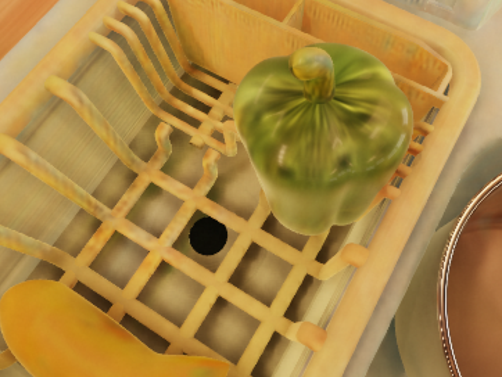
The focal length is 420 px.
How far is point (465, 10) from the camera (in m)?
0.143
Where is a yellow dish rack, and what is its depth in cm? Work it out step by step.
Location: (294, 4)
Edge pixels: (32, 70), (402, 250)
Size in pixels = sqrt((402 - 32)**2 + (250 - 70)**2) = 411 px
Actual size ~ 13.0 cm
Distance = focal length * actual size / size in pixels = 420 * 13.0 / 411 = 13.3 cm
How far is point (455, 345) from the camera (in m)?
0.161
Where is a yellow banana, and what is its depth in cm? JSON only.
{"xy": [89, 369], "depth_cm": 12.9}
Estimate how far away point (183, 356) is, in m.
0.141
